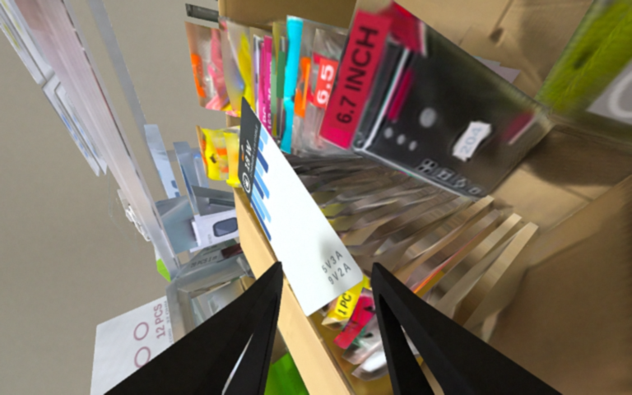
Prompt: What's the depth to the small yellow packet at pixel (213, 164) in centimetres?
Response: About 27cm.

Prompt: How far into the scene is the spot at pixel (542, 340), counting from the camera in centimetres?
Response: About 9cm.

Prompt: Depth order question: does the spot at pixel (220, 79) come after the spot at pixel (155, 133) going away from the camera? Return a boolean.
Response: False

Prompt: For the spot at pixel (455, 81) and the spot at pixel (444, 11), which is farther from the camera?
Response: The spot at pixel (444, 11).

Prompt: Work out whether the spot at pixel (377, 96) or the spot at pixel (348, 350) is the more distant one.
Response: The spot at pixel (348, 350).

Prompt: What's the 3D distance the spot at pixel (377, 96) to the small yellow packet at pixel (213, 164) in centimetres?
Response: About 23cm.

